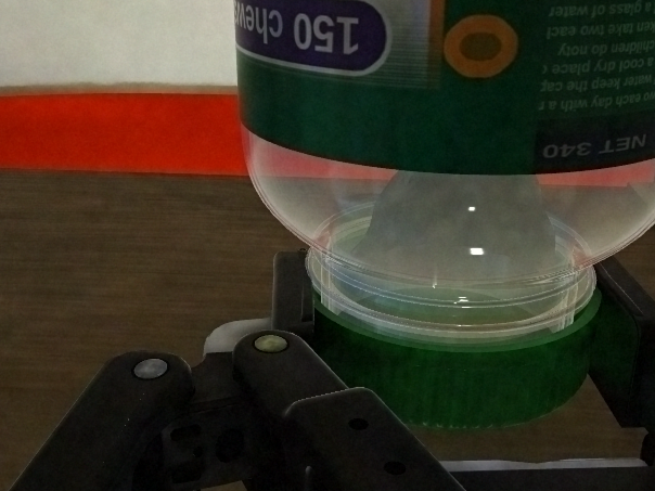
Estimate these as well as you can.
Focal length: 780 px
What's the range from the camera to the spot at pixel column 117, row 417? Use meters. around 0.104m
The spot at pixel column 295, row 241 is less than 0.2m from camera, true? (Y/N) N
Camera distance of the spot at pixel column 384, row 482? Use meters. around 0.086m
